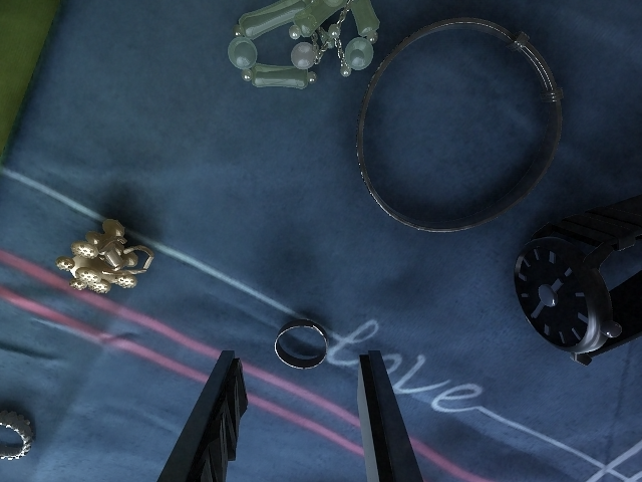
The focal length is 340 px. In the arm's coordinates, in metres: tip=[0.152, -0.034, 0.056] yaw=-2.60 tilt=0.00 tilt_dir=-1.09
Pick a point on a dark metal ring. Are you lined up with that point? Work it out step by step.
Dark metal ring: at (285, 355)
Spot straight below the gripper: (304, 339)
Offset right in the image ≈ -0.008 m
Offset up in the image ≈ -0.006 m
Image right, in the arm's axes = (cos(yaw), sin(yaw)) = (cos(-2.60), sin(-2.60)) = (-0.857, -0.516)
Image up, in the arm's axes = (-sin(yaw), cos(yaw)) = (0.516, -0.857)
Move = offset right * image right + offset up * image up = -0.008 * (-0.857, -0.516) + (-0.006) * (0.516, -0.857) = (0.004, 0.009) m
Goal = tip + move = (0.152, -0.034) + (0.004, 0.009) = (0.156, -0.025) m
Distance to move = sqrt(0.004^2 + 0.009^2) = 0.010 m
Lined up (within 0.02 m)? 0.010 < 0.02, so yes
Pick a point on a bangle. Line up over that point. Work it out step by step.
Bangle: at (531, 179)
Spot straight below the gripper: (304, 339)
Offset right in the image ≈ 0.071 m
Offset up in the image ≈ 0.064 m
Image right, in the arm's axes = (cos(yaw), sin(yaw)) = (cos(-2.60), sin(-2.60)) = (-0.857, -0.516)
Image up, in the arm's axes = (-sin(yaw), cos(yaw)) = (0.516, -0.857)
Move = offset right * image right + offset up * image up = 0.071 * (-0.857, -0.516) + 0.064 * (0.516, -0.857) = (-0.028, -0.091) m
Goal = tip + move = (0.152, -0.034) + (-0.028, -0.091) = (0.124, -0.125) m
Distance to move = sqrt((-0.028)^2 + (-0.091)^2) = 0.095 m
Lined up before the move (within 0.02 m)? 0.095 >= 0.02, so no
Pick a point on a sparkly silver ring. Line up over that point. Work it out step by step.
Sparkly silver ring: at (21, 428)
Spot straight below the gripper: (304, 339)
Offset right in the image ≈ -0.119 m
Offset up in the image ≈ -0.041 m
Image right, in the arm's axes = (cos(yaw), sin(yaw)) = (cos(-2.60), sin(-2.60)) = (-0.857, -0.516)
Image up, in the arm's axes = (-sin(yaw), cos(yaw)) = (0.516, -0.857)
Move = offset right * image right + offset up * image up = -0.119 * (-0.857, -0.516) + (-0.041) * (0.516, -0.857) = (0.081, 0.097) m
Goal = tip + move = (0.152, -0.034) + (0.081, 0.097) = (0.233, 0.063) m
Distance to move = sqrt(0.081^2 + 0.097^2) = 0.126 m
Lined up before the move (within 0.02 m)? 0.126 >= 0.02, so no
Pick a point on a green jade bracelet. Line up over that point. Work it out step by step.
Green jade bracelet: at (317, 11)
Spot straight below the gripper: (304, 339)
Offset right in the image ≈ 0.006 m
Offset up in the image ≈ 0.106 m
Image right, in the arm's axes = (cos(yaw), sin(yaw)) = (cos(-2.60), sin(-2.60)) = (-0.857, -0.516)
Image up, in the arm's axes = (-sin(yaw), cos(yaw)) = (0.516, -0.857)
Move = offset right * image right + offset up * image up = 0.006 * (-0.857, -0.516) + 0.106 * (0.516, -0.857) = (0.050, -0.094) m
Goal = tip + move = (0.152, -0.034) + (0.050, -0.094) = (0.202, -0.128) m
Distance to move = sqrt(0.050^2 + (-0.094)^2) = 0.106 m
Lined up before the move (within 0.02 m)? 0.106 >= 0.02, so no
